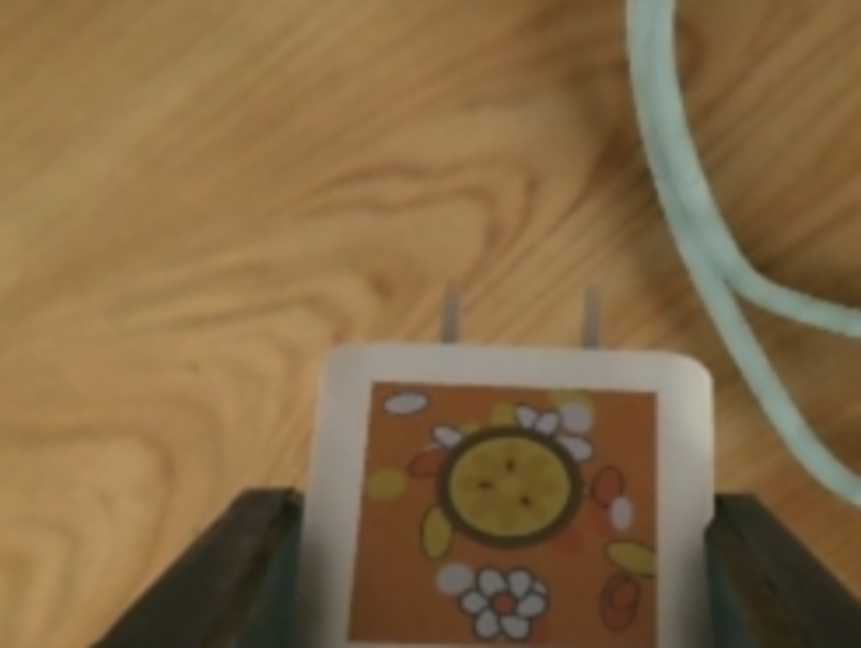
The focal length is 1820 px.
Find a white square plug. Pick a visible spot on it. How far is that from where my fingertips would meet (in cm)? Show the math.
Where the fingertips would meet: at (504, 454), depth ~ 14.5 cm
White square plug: at (547, 485), depth ~ 13.9 cm
Forward = object depth - fingertip depth = 13.9 - 14.5 = -0.6 cm
Right of the fingertips ~ 0.3 cm
Down from the fingertips ~ 0.2 cm
Total distance = sqrt(forward**2 + right**2 + down**2) = sqrt((-0.6)**2 + 0.3**2 + 0.2**2) = 0.7 cm
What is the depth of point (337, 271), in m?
0.259
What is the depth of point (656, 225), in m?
0.255
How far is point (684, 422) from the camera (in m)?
0.143
